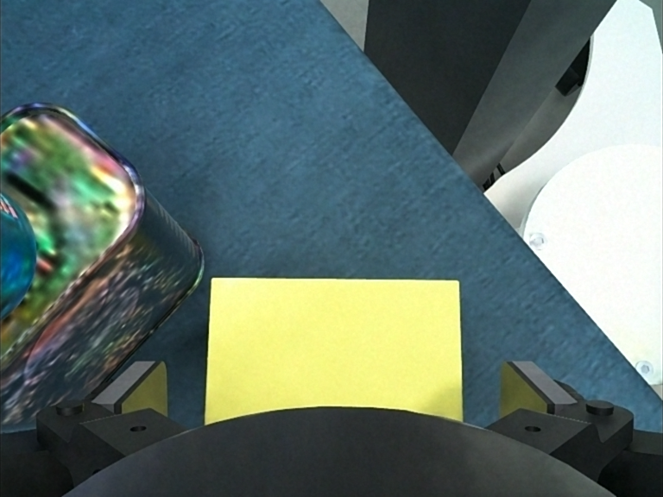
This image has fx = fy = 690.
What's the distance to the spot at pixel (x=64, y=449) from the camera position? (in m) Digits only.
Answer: 0.12
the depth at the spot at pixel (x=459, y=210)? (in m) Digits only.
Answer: 0.27
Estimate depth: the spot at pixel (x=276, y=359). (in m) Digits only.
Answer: 0.19
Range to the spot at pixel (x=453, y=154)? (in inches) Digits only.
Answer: 26
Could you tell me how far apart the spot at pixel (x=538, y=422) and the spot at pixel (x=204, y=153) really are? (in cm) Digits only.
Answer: 20
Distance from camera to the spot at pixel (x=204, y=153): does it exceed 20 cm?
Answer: yep
